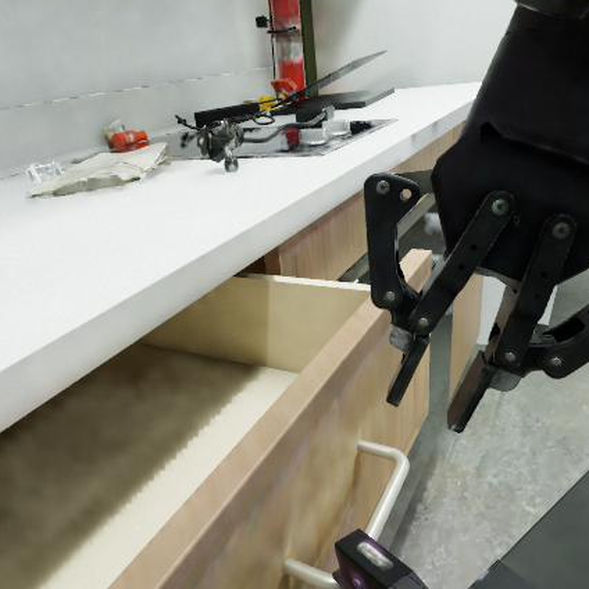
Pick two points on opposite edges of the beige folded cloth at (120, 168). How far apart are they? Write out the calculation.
Actual span ≈ 18.3 cm
Endpoints: (40, 182), (172, 159)
Apparent span = √((172 − 40)² + (182 − 159)²) = 134 px
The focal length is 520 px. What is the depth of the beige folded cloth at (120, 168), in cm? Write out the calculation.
Depth = focal length × actual span / apparent span = 520 × 18.3 / 134 = 71.0 cm
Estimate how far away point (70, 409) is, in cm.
51.7
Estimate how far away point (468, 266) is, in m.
0.21
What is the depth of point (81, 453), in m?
0.45
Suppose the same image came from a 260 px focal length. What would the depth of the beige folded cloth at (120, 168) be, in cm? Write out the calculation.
Depth = focal length × actual span / apparent span = 260 × 18.3 / 134 = 35.5 cm
